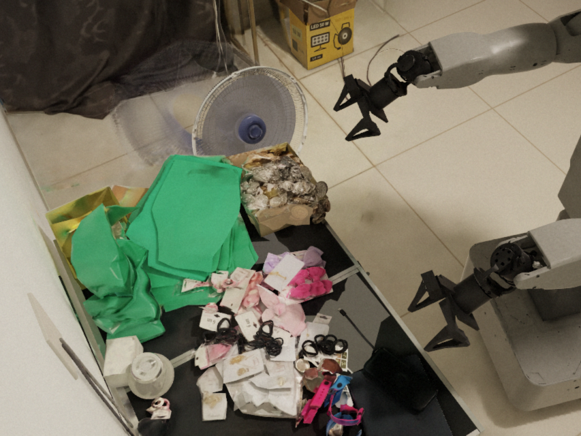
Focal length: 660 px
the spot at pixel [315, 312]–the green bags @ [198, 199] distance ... 0.39 m
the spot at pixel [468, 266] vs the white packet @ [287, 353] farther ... The spot at pixel [468, 266]
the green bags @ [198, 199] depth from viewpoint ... 1.58 m
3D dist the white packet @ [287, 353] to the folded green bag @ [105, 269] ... 0.43 m
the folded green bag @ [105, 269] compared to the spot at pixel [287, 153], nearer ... The folded green bag @ [105, 269]
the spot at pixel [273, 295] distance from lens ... 1.46 m
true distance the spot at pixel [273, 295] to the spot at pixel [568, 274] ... 0.62 m
